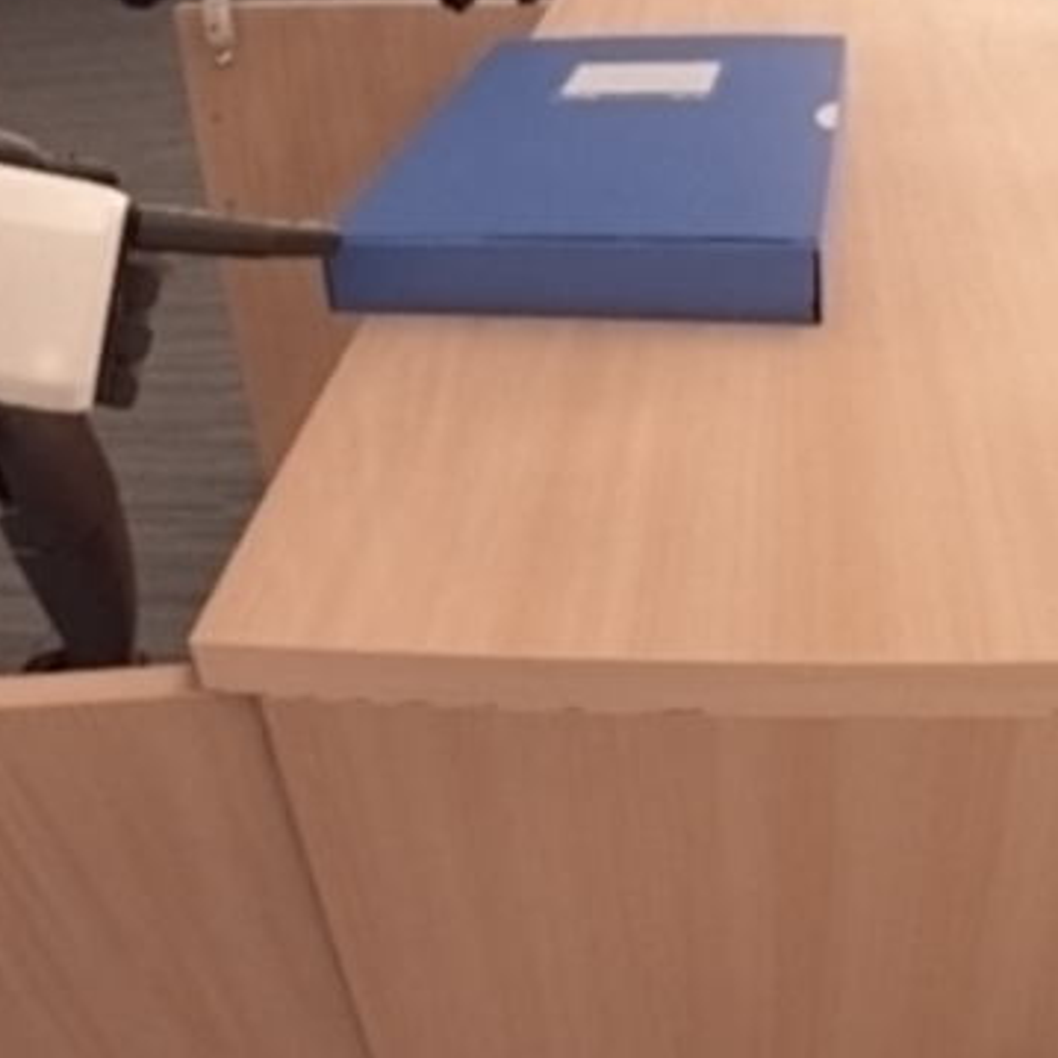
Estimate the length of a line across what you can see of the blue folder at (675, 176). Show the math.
True size: about 22.6 cm
Edges: (380, 168), (839, 181)
Size in the image = sqrt((839 - 380)^2 + (181 - 168)^2) = 459 px
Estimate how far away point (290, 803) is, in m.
0.48
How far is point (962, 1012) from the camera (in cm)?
50.0
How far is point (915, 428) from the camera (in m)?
0.53
